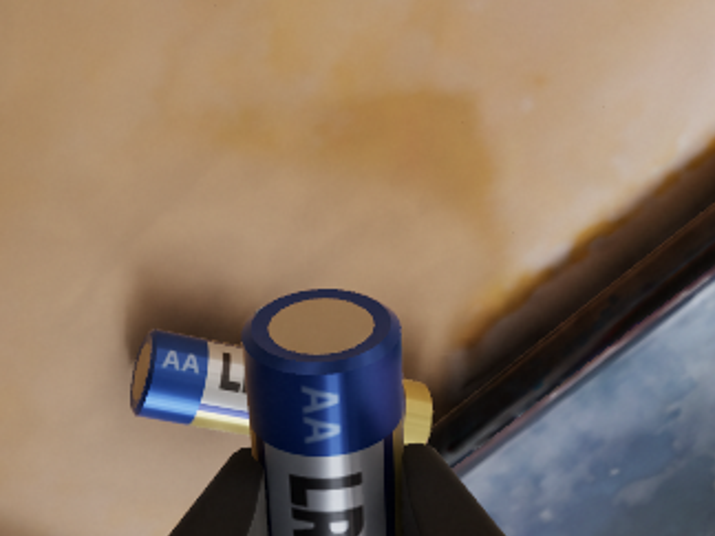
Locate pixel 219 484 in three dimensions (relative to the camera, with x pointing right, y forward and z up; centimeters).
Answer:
(-1.2, 10.2, -1.9)

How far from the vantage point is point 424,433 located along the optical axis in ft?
0.654

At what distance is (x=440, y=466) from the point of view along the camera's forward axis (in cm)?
10.5

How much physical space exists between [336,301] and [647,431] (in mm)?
118

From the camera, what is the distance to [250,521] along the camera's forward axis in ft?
0.306

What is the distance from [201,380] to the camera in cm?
18.6

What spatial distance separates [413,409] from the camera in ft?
0.653

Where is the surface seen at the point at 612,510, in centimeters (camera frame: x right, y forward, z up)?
(4.7, 21.7, -4.5)

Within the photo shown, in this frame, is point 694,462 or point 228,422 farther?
point 694,462

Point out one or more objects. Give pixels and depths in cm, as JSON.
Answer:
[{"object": "aa battery", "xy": [159, 380], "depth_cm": 18.3}]

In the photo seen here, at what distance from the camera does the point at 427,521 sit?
0.092m

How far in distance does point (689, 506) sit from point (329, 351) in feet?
0.466

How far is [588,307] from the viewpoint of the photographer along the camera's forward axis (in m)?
0.203

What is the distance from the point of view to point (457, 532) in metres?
0.089

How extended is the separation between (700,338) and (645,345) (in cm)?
1.0
